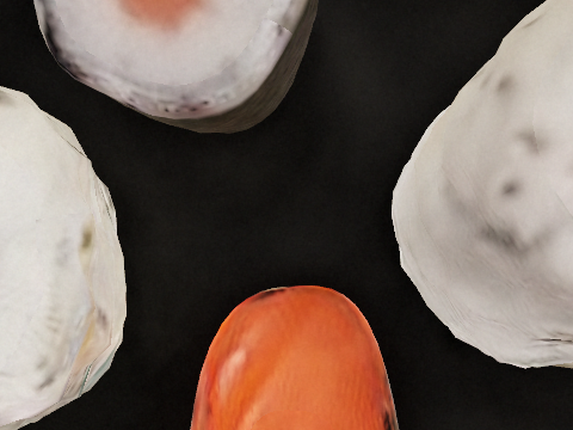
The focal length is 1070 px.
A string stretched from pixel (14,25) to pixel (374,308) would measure 6.6 centimetres.
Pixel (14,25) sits 15.4 centimetres from the camera.
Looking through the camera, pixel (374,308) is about 15.0 centimetres away.
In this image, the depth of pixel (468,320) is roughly 13.3 centimetres.
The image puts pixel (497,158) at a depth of 11.5 centimetres.
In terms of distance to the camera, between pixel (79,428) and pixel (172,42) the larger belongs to pixel (79,428).
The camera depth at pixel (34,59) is 15.4 centimetres.
